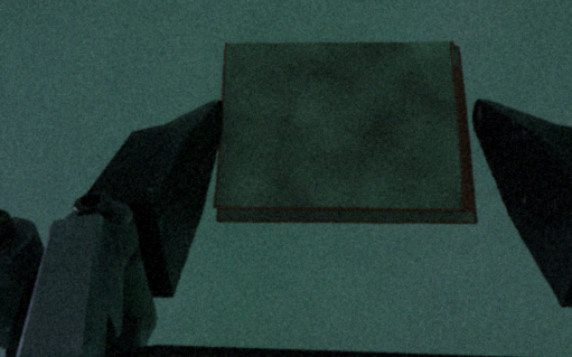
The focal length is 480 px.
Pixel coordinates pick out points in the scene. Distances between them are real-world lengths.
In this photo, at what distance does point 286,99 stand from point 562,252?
0.077 metres

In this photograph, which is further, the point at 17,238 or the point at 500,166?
the point at 500,166

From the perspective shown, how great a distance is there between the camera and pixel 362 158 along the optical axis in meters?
0.126

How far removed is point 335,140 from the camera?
128mm

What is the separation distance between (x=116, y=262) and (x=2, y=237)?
0.65 inches

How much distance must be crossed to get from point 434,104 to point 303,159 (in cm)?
3.8

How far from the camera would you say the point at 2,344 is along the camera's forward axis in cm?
7.0

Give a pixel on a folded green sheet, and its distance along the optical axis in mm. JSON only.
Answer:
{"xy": [340, 103], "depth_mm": 131}

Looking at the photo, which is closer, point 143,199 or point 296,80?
point 143,199

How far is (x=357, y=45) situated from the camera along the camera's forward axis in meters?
0.136

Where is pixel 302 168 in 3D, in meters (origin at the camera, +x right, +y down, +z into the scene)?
(0.004, -0.003, 0.126)

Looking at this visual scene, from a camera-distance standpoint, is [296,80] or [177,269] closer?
[177,269]

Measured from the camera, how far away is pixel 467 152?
12.9 cm

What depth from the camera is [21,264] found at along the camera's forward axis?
2.56 inches

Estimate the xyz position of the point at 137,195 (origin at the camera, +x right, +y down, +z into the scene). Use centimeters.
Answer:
(-2.4, 0.3, 7.7)

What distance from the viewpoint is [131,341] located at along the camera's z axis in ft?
0.234

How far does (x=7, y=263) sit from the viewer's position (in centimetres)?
6.1

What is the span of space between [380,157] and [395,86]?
21 mm
